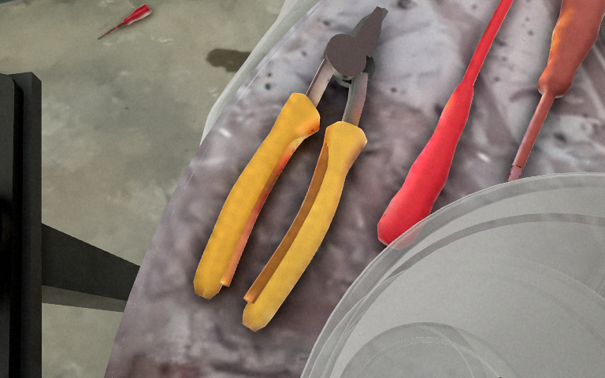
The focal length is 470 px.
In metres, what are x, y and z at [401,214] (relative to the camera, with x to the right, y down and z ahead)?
(0.054, 0.014, 0.259)

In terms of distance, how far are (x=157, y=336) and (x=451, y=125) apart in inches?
8.16

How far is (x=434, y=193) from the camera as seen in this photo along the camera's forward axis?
0.267 meters

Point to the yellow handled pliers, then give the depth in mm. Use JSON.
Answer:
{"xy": [229, 238], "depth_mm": 259}

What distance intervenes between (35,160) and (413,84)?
0.241m

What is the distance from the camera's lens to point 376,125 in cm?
29.9

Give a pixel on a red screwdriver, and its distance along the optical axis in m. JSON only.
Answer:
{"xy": [428, 177], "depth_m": 0.267}

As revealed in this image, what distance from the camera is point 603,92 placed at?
0.310 m

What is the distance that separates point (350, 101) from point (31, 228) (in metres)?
0.199

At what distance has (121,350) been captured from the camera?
256mm

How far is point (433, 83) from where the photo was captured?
309 millimetres

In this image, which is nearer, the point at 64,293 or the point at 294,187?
the point at 294,187

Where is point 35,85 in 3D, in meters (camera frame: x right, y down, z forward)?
(-0.169, -0.066, 0.299)

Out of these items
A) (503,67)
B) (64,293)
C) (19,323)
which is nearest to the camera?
(19,323)

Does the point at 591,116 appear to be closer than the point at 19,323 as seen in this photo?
No

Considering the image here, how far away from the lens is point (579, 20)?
0.296 meters

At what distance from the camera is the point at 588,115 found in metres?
0.304

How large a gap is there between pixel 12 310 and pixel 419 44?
0.290 metres

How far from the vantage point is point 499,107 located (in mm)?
305
